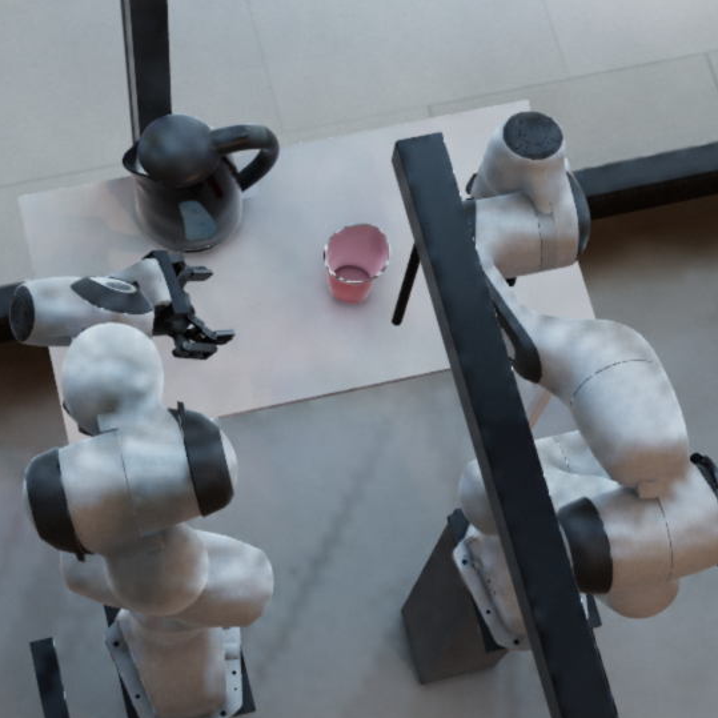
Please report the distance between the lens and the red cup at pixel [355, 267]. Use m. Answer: 2.64 m.
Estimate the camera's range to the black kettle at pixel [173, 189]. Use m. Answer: 2.44 m.
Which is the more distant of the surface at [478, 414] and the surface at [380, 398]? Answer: The surface at [380, 398].
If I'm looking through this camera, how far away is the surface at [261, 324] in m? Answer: 2.59 m.
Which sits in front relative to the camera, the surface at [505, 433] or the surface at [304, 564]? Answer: The surface at [505, 433].
